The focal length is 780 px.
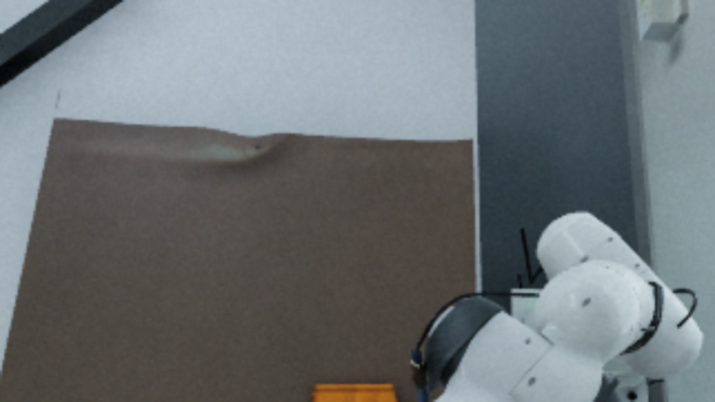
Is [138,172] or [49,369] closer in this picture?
[49,369]

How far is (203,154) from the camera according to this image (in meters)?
1.403

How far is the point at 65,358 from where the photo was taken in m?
1.262

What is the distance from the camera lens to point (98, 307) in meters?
1.297

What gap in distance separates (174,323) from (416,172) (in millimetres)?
499

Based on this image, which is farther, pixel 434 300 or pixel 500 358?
pixel 434 300

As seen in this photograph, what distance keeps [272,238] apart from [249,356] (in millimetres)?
209

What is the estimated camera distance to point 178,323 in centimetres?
128.9

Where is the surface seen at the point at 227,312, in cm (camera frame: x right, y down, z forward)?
(-22.0, 18.7, 129.8)

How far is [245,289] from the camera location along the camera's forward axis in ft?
4.310

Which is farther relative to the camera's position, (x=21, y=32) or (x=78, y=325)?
(x=21, y=32)

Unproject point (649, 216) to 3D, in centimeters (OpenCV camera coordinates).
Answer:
(76.3, 4.2, 209.2)

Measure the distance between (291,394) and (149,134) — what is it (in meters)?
0.546

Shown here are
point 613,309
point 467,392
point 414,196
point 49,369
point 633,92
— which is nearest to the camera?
point 467,392

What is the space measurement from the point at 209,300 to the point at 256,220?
0.535 feet

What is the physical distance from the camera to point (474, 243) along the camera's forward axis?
135.3 cm

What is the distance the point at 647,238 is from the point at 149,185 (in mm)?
1336

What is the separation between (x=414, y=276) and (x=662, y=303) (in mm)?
446

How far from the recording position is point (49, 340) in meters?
1.273

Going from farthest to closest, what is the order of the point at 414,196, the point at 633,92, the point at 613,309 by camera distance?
the point at 633,92 > the point at 414,196 > the point at 613,309

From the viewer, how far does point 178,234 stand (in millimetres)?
1350

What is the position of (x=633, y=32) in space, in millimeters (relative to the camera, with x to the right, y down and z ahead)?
(791, -484, 2310)

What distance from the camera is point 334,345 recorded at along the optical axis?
1280 millimetres
